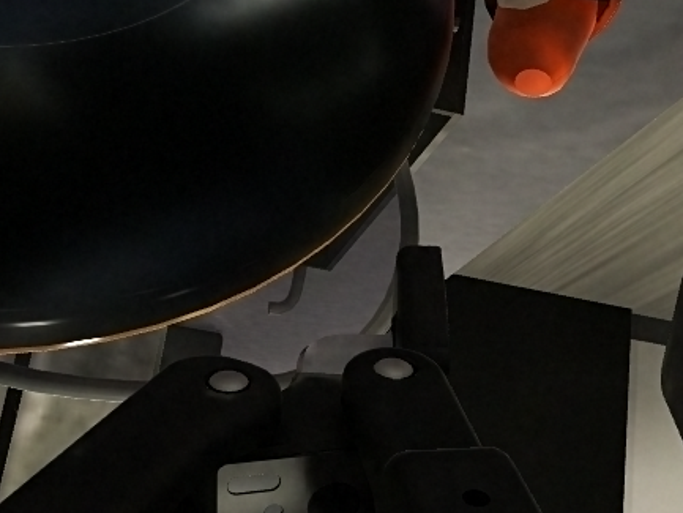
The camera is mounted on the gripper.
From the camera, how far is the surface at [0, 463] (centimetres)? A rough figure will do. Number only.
138

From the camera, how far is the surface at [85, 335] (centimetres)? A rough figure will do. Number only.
20

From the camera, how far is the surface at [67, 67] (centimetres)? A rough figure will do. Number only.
20

